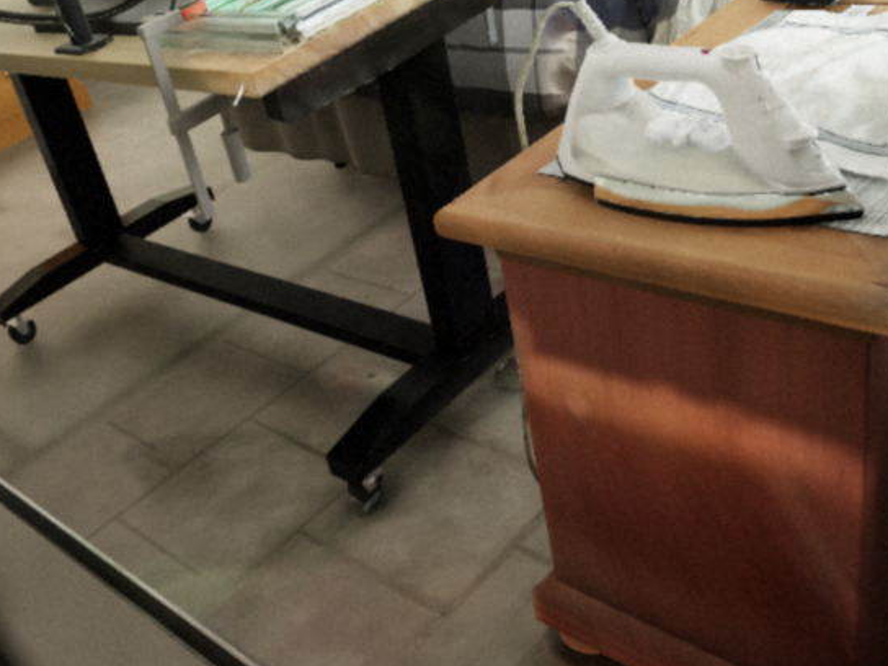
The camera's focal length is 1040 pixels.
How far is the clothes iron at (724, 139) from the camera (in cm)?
83.7
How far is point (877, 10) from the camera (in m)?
1.14
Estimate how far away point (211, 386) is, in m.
2.00
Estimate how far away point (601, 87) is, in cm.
89.1
